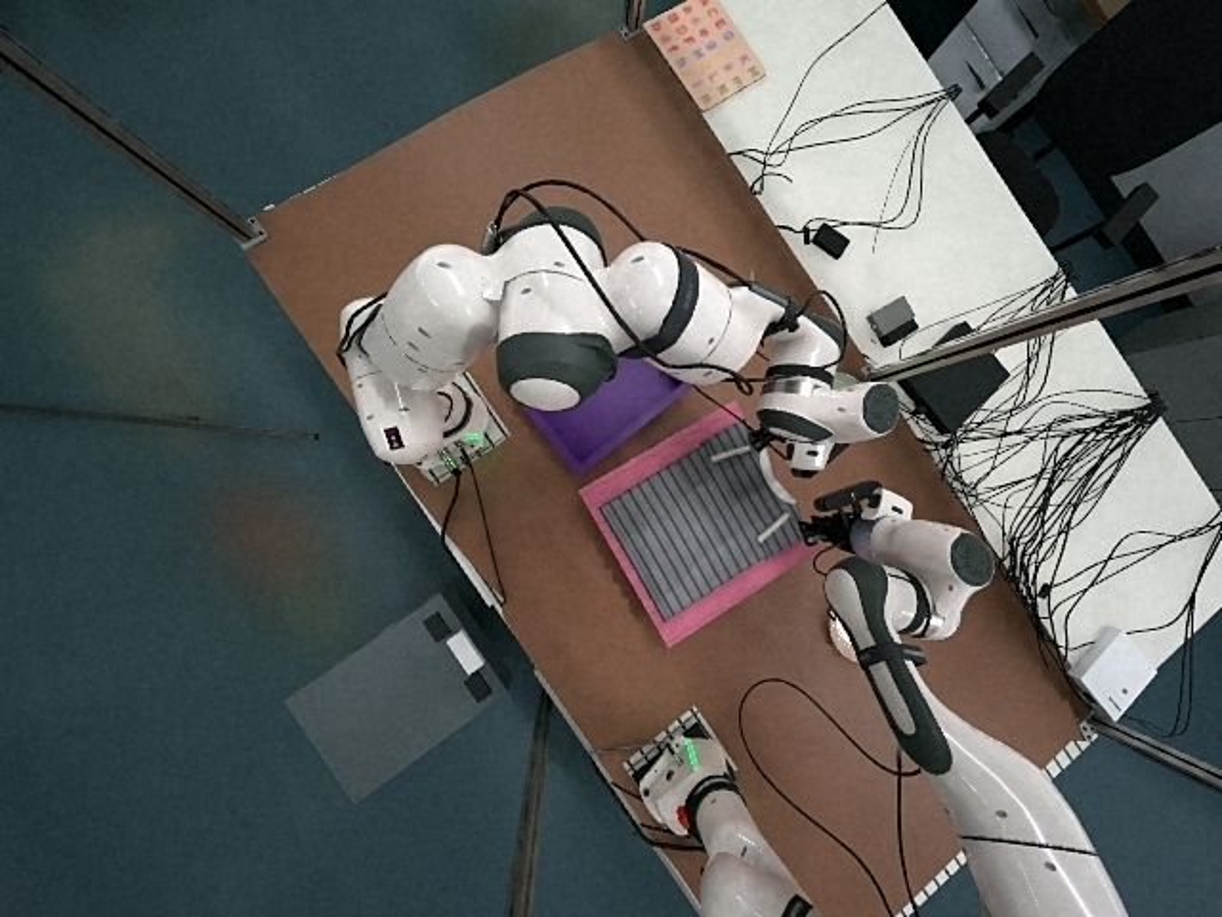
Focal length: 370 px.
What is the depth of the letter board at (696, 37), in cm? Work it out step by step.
True size ≈ 29.7 cm
Edge pixels: (676, 6), (734, 95)
Size in the image = sqrt((734 - 676)^2 + (95 - 6)^2) = 106 px
Depth = focal length * true size / size in the image = 370 * 29.7 / 106 = 103.7 cm
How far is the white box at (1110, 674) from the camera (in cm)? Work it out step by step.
True size ≈ 20.5 cm
Edge pixels: (1089, 698), (1135, 647)
Size in the image = sqrt((1135 - 1089)^2 + (698 - 647)^2) = 69 px
Depth = focal length * true size / size in the image = 370 * 20.5 / 69 = 109.9 cm
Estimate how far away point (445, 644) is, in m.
1.006
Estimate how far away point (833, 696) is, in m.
0.973
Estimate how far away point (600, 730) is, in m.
0.910
